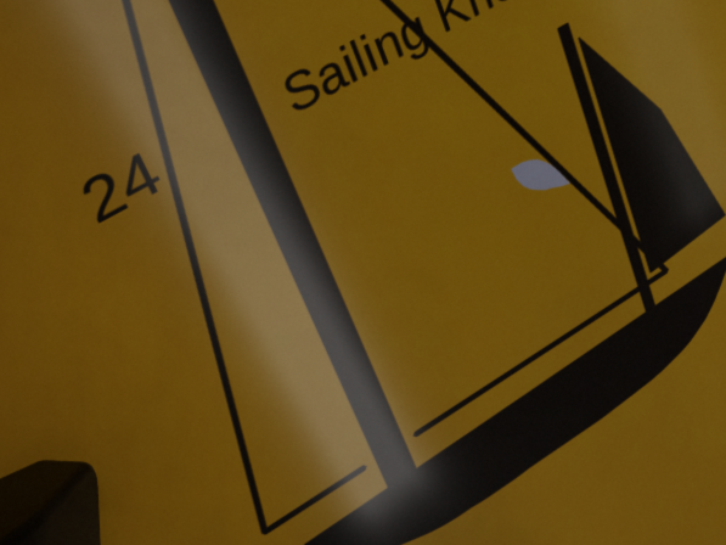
camera range to the surface at (254, 187) ... 16.9 centimetres
depth at the surface at (703, 229) ... 20.2 centimetres
distance from camera to the surface at (32, 128) ... 15.5 centimetres
lens-to-surface at (583, 7) distance ... 18.2 centimetres
depth at the surface at (432, 425) ... 19.0 centimetres
